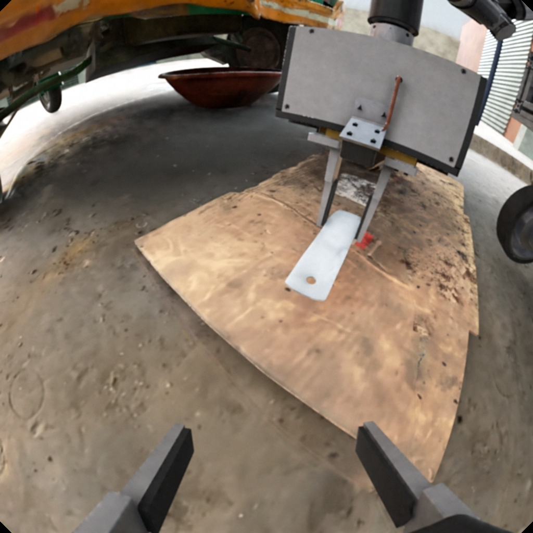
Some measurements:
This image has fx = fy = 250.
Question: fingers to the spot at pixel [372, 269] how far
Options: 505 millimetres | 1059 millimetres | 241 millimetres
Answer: 241 millimetres

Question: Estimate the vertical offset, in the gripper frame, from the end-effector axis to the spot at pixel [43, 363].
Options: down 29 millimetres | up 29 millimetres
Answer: down 29 millimetres

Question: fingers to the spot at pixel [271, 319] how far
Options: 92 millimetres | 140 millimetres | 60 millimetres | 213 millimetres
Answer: 140 millimetres

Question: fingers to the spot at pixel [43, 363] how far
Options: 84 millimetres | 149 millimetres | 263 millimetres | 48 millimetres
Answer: 263 millimetres

